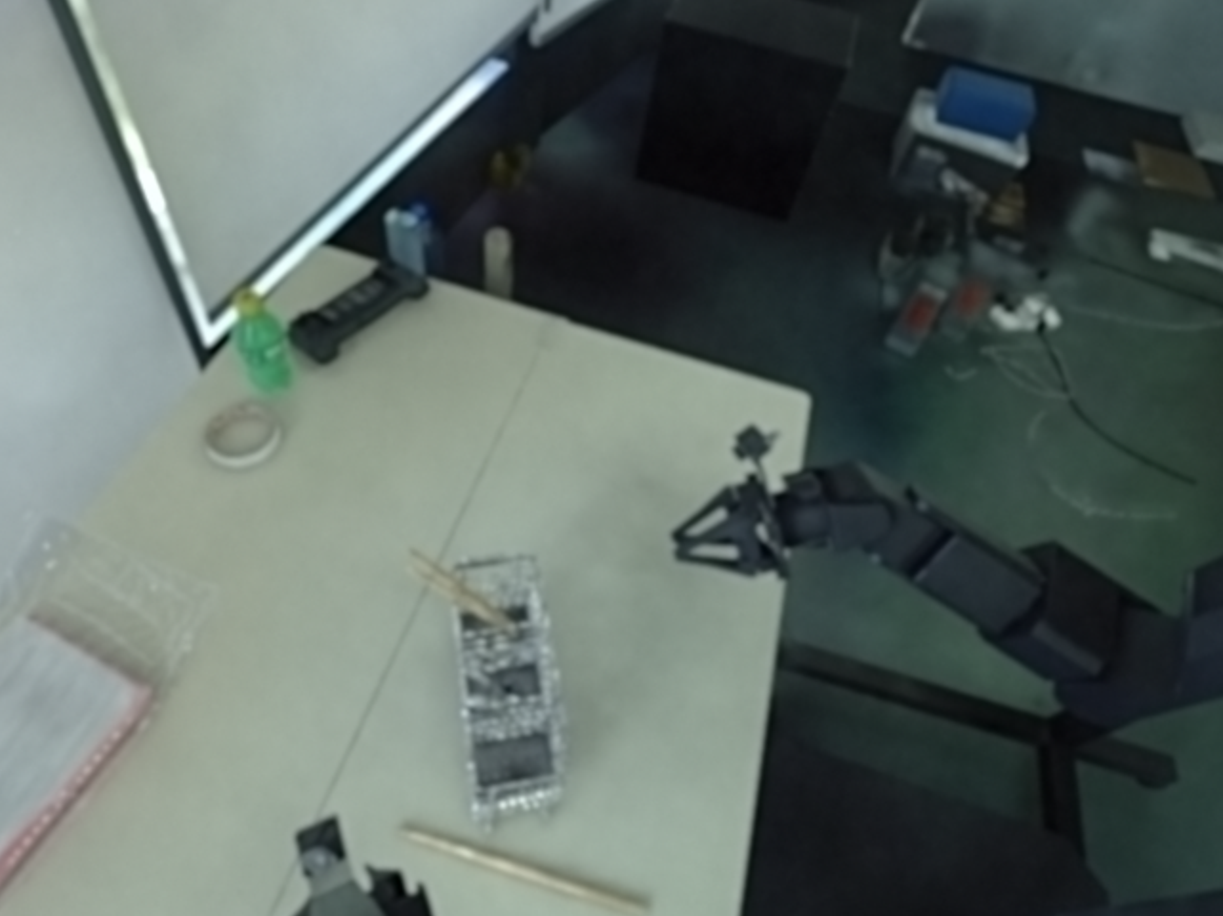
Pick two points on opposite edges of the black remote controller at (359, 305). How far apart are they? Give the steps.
Actual size: about 20.8 cm
Edge pixels: (297, 349), (412, 269)
Apparent size = sqrt((412 - 297)^2 + (349 - 269)^2) = 140 px
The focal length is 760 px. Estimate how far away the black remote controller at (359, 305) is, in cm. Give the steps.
Distance = focal length * actual size / apparent size = 760 * 20.8 / 140 = 112.9 cm
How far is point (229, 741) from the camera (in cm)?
74.4
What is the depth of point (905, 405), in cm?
217.3
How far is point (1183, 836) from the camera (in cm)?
152.5
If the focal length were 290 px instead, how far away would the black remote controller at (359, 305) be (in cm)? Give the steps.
Distance = focal length * actual size / apparent size = 290 * 20.8 / 140 = 43.1 cm
